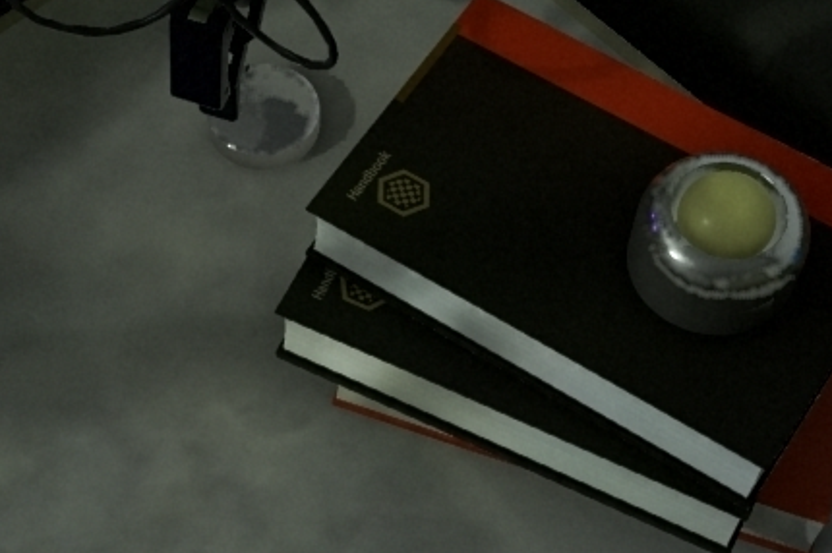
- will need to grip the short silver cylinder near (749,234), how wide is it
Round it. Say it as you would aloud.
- seven centimetres
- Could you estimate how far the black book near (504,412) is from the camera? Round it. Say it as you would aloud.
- eighty-nine centimetres
